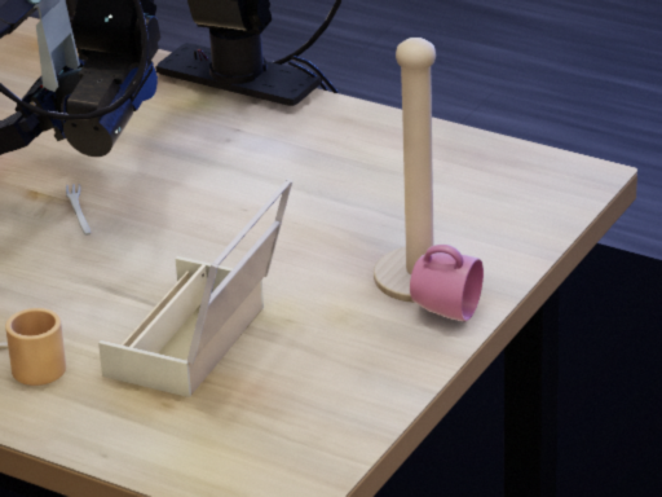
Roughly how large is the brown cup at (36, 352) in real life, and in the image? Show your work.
True size ≈ 7.9 cm
Edges: (31, 308), (41, 384)
Size in pixels = √((41 - 31)² + (384 - 308)²) = 77 px
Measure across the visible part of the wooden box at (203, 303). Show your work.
True size ≈ 22.7 cm
Edges: (131, 383), (283, 218)
Size in pixels = √((283 - 131)² + (383 - 218)²) = 224 px
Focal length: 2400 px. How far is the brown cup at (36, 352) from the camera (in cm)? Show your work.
Distance = focal length · true size / size in pixels = 2400 · 7.9 / 77 = 246.2 cm
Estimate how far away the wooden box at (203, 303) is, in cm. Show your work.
Distance = focal length · true size / size in pixels = 2400 · 22.7 / 224 = 243.2 cm
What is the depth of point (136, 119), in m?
2.879
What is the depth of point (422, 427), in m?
2.376
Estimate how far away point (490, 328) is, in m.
2.481
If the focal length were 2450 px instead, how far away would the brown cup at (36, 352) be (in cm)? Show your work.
Distance = focal length · true size / size in pixels = 2450 · 7.9 / 77 = 251.4 cm
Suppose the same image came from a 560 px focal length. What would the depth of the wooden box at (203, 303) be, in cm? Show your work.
Distance = focal length · true size / size in pixels = 560 · 22.7 / 224 = 56.8 cm
